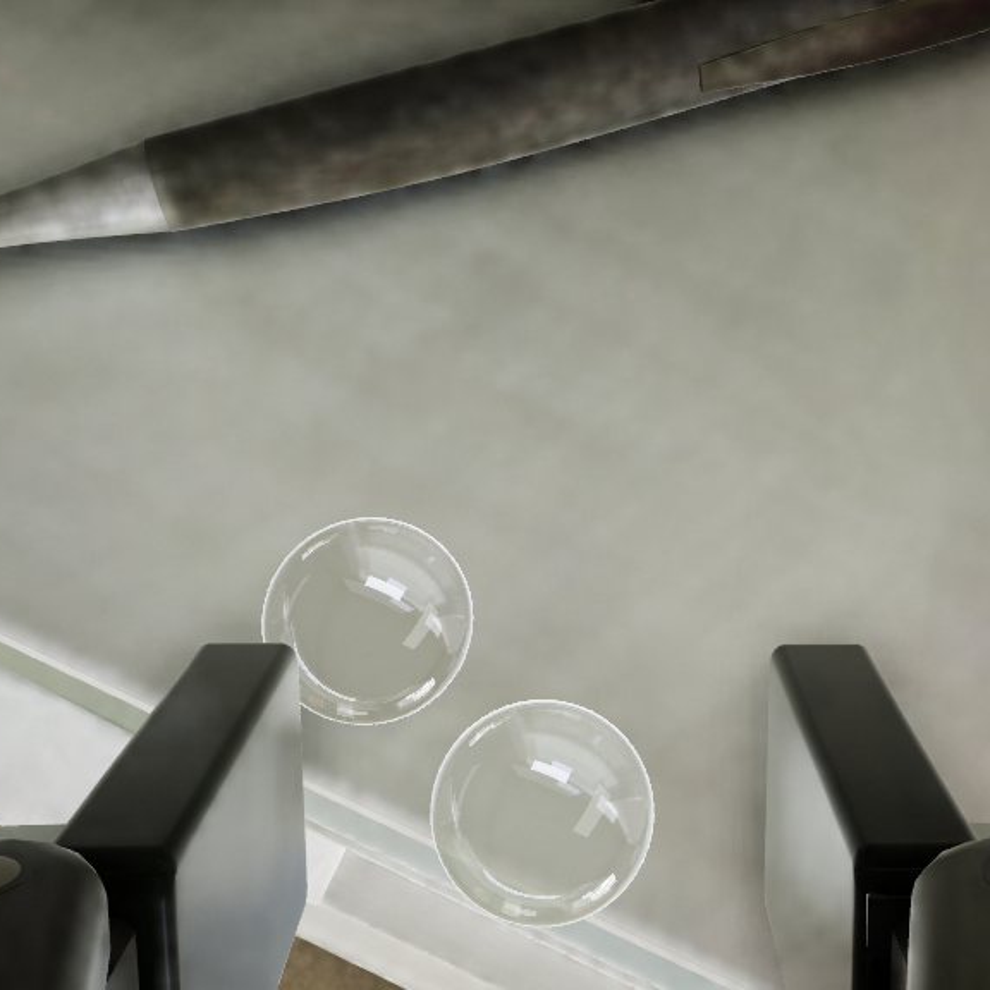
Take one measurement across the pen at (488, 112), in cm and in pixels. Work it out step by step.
Real size: about 1.1 cm
Edge pixels: (472, 50), (501, 161)
Size in the image = sqrt((501 - 472)^2 + (161 - 50)^2) = 115 px
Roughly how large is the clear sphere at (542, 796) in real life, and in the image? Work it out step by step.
Real size: about 1.9 cm
Edge pixels: (542, 699), (542, 926)
Size in the image = 926 - 699 = 227 px
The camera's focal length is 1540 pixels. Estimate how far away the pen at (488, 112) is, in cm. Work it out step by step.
Distance from the camera = focal length * real size / size in the image = 1540 * 1.1 / 115 = 14.7 cm
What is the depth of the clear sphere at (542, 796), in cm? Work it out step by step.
Distance from the camera = focal length * real size / size in the image = 1540 * 1.9 / 227 = 12.9 cm
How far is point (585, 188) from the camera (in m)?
0.16
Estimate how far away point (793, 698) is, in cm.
10.3
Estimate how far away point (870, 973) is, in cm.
8.0
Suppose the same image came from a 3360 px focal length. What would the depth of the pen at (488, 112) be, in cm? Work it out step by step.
Distance from the camera = focal length * real size / size in the image = 3360 * 1.1 / 115 = 32.1 cm
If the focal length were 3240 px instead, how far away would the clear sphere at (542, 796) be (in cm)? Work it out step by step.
Distance from the camera = focal length * real size / size in the image = 3240 * 1.9 / 227 = 27.1 cm
